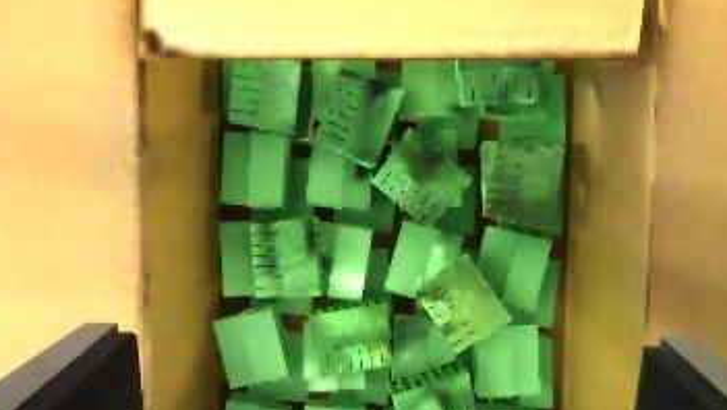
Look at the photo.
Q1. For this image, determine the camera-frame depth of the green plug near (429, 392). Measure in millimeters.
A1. 193 millimeters or so.

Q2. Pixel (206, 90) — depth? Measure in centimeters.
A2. Around 21.8 centimeters.

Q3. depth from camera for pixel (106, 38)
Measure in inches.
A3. About 6.5 inches.

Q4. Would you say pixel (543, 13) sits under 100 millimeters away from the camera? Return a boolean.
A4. false

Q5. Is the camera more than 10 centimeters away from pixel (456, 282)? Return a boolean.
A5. true

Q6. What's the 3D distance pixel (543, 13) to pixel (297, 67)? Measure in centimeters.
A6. 7.9 centimeters or so.

